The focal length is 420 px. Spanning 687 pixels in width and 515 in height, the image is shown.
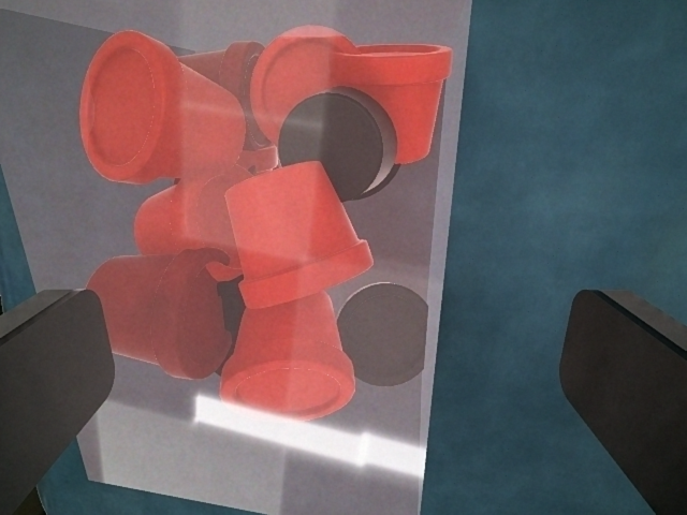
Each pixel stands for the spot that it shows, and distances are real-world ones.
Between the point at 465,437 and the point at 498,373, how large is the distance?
3.5 centimetres

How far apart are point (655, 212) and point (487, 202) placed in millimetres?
51

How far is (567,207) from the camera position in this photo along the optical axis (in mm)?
136

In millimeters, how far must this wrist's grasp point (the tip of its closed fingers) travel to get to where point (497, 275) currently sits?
87

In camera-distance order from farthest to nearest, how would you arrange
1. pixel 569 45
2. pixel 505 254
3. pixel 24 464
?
pixel 505 254 → pixel 569 45 → pixel 24 464

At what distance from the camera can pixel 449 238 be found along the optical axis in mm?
147

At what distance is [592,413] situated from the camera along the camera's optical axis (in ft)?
0.227

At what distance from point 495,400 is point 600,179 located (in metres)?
0.092

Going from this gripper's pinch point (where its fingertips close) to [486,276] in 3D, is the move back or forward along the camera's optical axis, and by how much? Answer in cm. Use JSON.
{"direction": "forward", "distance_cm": 6.7}

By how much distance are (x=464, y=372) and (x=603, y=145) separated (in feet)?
0.309

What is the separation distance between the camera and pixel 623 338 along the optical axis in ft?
0.202

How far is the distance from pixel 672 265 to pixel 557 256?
35 mm

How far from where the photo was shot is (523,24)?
0.397ft

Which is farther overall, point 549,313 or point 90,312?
point 549,313

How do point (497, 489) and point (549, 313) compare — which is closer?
point (549, 313)

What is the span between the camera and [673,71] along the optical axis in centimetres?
11.8

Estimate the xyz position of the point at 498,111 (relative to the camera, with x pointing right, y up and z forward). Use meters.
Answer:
(0.049, 0.046, 0.130)

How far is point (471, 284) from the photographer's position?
5.97 inches

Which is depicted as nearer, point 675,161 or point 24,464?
point 24,464

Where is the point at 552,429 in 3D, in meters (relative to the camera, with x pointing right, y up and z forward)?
(0.084, -0.069, 0.166)

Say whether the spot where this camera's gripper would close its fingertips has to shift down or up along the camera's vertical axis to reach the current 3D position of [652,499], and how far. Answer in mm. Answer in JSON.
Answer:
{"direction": "down", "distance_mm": 20}

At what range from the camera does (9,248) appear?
0.612 feet

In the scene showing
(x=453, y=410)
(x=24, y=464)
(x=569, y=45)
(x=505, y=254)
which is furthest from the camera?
(x=453, y=410)

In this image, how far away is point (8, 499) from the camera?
0.054 m

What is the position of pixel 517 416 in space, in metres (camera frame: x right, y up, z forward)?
(0.070, -0.064, 0.167)

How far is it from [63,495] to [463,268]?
265 mm

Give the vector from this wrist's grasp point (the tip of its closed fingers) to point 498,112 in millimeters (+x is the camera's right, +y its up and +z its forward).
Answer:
(50, 58, 48)
